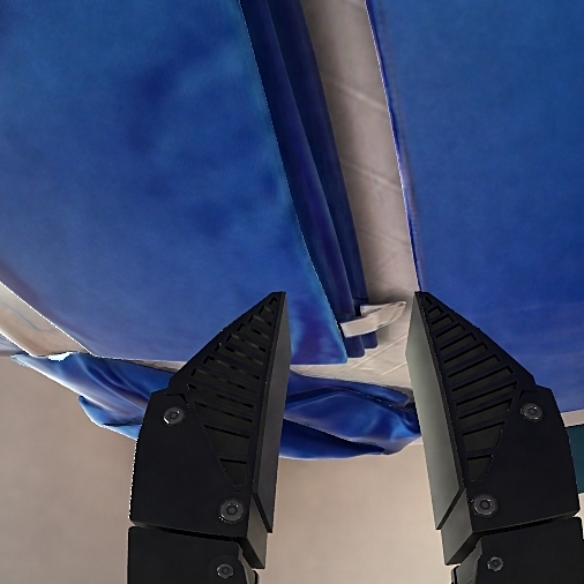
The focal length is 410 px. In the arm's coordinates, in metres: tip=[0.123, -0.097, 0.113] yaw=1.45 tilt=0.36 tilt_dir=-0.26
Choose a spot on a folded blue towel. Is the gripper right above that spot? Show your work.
Folded blue towel: pixel (17, 91)
Going straight down, the gripper lands at: (355, 147)
Error right in the image: about -0.150 m
Error up in the image: about 0.054 m
Image right, in the arm's axes = (cos(yaw), sin(yaw)) = (cos(1.45), sin(1.45)) = (0.121, 0.993)
Image up, in the arm's axes = (-sin(yaw), cos(yaw)) = (-0.993, 0.121)
Move = error right * image right + error up * image up = -0.150 * (0.121, 0.993) + 0.054 * (-0.993, 0.121) = (-0.072, -0.142) m
Target = tip + move = (0.123, -0.097) + (-0.072, -0.142) = (0.051, -0.239) m
Distance to move = sqrt((-0.072)^2 + (-0.142)^2) = 0.159 m
Lined up (within 0.02 m)? 0.159 >= 0.02, so no
